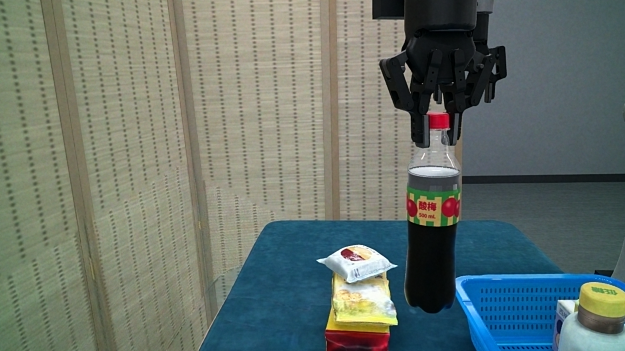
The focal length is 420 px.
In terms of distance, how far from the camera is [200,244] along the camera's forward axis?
1552mm

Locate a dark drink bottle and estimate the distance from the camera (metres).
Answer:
(426, 284), 0.504 metres

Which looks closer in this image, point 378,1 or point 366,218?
point 378,1

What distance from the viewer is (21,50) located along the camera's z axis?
86.9 centimetres

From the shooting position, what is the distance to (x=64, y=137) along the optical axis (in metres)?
0.980

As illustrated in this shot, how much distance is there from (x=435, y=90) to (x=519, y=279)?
1.217 ft

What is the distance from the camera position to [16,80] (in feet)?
2.820

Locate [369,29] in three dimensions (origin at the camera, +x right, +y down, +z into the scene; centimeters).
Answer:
(18.5, -47.7, 138.5)

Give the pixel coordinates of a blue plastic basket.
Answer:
(509,338)

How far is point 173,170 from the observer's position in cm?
138.5

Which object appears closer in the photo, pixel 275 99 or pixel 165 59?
pixel 165 59

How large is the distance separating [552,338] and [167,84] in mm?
1204

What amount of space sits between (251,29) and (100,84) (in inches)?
20.34

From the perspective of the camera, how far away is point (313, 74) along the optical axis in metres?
1.428

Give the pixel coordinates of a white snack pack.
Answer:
(353, 259)

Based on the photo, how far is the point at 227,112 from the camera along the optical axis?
1.448 metres

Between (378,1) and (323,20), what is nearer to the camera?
(378,1)

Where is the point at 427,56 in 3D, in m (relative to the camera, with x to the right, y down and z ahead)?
(0.123, -0.127, 0.455)

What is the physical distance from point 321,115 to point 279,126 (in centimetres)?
15.0

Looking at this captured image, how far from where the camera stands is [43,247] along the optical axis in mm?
934
